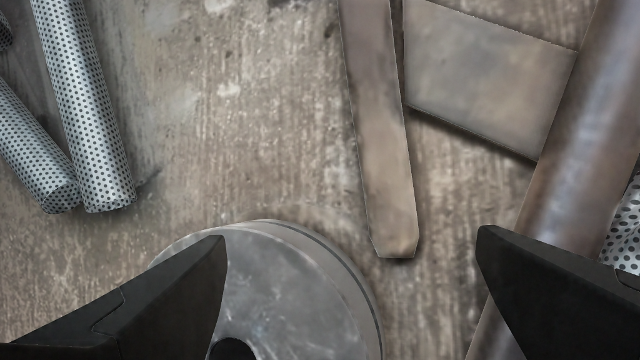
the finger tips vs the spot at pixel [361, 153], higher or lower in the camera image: Lower.
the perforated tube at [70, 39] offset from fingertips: 213 millimeters left; 54 millimeters up; 263 millimeters forward.
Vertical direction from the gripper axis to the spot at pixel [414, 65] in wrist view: Up.
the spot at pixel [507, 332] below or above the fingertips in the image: Below.
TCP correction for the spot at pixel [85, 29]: 208 millimeters left; 62 millimeters up.
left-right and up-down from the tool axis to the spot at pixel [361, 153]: 24 millimeters right; 19 millimeters down.
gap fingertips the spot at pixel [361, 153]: 165 millimeters.
